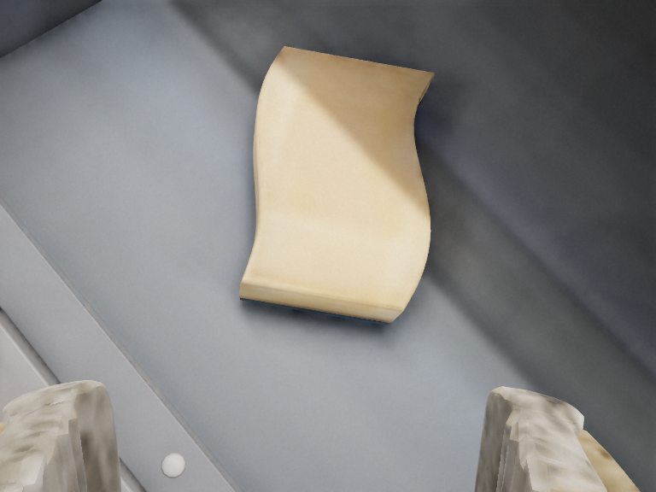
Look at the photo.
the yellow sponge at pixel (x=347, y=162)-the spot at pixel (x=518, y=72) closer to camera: the yellow sponge at pixel (x=347, y=162)
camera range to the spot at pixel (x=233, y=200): 28.5 cm
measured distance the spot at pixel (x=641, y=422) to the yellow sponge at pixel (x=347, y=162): 17.3 cm
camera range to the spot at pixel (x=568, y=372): 27.8 cm
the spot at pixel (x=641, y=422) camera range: 27.5 cm
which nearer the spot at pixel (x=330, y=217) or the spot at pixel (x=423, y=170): the spot at pixel (x=330, y=217)
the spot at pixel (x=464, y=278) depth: 28.7 cm
